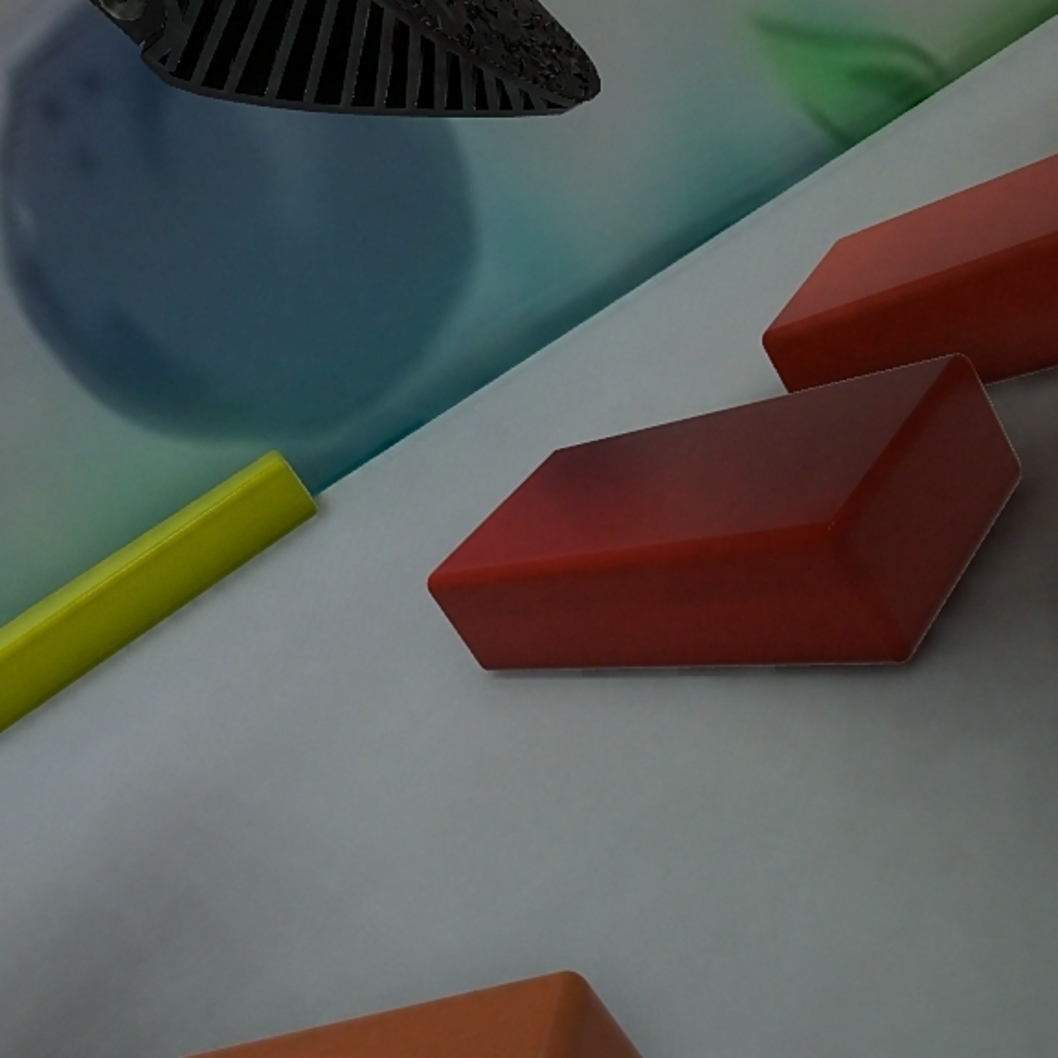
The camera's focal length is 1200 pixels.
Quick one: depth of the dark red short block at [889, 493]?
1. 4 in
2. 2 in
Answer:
1
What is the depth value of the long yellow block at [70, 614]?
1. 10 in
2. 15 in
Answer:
1
